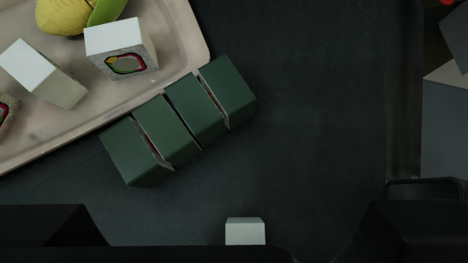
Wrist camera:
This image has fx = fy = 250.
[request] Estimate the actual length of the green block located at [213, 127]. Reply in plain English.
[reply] Tip to tip, the green block located at [213, 127] measures about 4.7 centimeters.
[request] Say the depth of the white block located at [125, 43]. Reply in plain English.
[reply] The distance between the lens and the white block located at [125, 43] is 16.1 centimeters.
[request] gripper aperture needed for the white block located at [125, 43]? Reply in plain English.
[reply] The width across the white block located at [125, 43] works out to 4.6 centimeters.
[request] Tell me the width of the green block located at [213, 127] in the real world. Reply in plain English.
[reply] The real width of the green block located at [213, 127] is roughly 2.1 centimeters.
